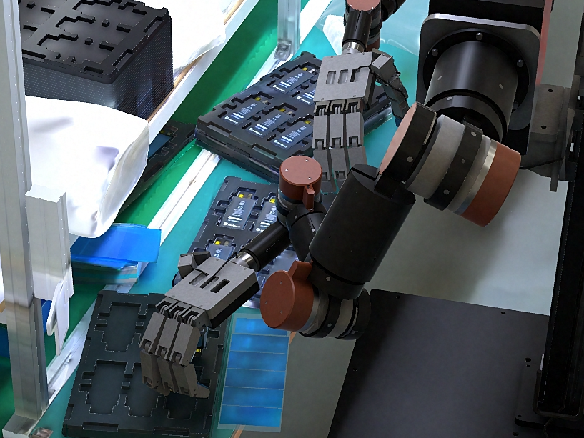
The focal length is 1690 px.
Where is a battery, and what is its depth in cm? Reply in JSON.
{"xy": [244, 206], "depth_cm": 313.0}
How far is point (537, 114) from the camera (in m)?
2.895
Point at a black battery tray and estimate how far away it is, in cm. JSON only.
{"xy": [304, 148], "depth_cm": 321.7}
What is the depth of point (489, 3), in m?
2.642
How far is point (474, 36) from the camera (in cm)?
262.6
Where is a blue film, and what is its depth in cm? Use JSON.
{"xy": [244, 341], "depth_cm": 284.6}
